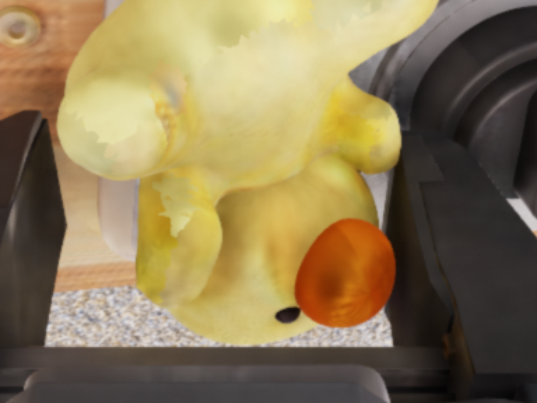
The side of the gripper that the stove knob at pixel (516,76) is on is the right.
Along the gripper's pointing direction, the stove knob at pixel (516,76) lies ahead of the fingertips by 0.8 centimetres.
